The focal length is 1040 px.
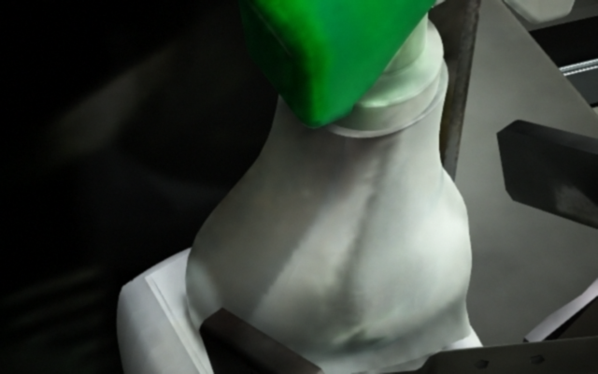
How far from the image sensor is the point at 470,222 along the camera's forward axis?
47.8 centimetres

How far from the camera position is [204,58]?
0.803 feet

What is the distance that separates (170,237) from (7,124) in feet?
0.203

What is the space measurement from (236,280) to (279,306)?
1.1cm

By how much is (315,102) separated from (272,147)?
0.101 feet

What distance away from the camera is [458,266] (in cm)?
24.5

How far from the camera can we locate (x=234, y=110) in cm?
25.9

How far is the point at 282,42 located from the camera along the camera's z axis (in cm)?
18.5

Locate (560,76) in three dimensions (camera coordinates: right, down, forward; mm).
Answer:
(140, -59, 555)

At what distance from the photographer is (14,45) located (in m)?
0.223

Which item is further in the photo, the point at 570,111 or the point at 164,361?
the point at 570,111

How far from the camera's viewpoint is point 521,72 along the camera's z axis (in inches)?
21.94

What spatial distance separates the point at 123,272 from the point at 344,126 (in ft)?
0.336

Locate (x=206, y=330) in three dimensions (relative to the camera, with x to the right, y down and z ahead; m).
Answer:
(-0.019, 0.030, 0.214)

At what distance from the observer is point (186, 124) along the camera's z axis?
25.6cm

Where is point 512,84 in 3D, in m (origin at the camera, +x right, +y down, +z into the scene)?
(0.113, -0.054, 0.550)

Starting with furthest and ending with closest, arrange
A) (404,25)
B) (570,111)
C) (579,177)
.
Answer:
(570,111) → (579,177) → (404,25)

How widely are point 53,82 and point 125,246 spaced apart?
0.060 m

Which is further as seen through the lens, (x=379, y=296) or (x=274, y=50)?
(x=379, y=296)

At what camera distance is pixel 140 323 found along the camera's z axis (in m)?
0.259

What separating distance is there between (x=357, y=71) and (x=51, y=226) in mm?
104

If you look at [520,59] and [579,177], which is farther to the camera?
[520,59]

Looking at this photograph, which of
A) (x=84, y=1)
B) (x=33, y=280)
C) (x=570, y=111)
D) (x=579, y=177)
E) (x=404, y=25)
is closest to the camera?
(x=404, y=25)
